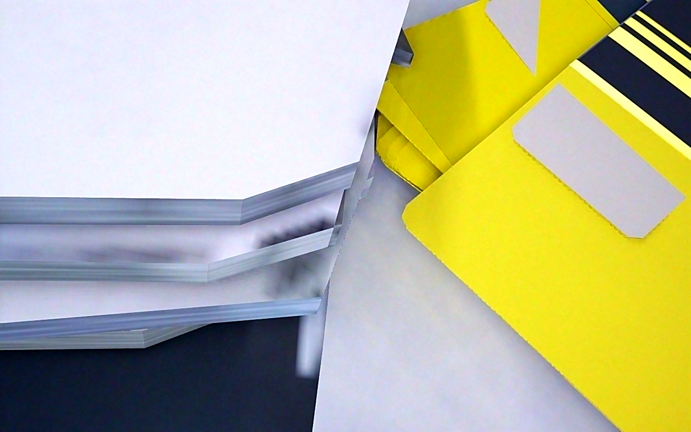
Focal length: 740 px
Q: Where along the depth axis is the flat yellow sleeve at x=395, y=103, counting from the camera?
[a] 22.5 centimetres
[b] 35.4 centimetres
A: a
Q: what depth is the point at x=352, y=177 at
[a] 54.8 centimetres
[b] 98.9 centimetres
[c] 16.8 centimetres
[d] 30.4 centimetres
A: c
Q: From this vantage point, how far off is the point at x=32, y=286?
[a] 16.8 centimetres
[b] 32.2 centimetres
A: a
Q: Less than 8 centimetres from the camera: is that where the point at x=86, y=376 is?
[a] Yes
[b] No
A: b
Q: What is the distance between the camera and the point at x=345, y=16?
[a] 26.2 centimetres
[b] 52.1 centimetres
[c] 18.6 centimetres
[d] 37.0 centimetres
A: c
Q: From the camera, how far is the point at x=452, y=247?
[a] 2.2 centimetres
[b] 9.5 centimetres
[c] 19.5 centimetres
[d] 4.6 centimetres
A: c
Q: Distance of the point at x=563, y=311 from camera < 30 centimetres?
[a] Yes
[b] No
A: a
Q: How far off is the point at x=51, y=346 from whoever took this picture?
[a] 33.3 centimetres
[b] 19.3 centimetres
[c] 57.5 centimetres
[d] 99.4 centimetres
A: b
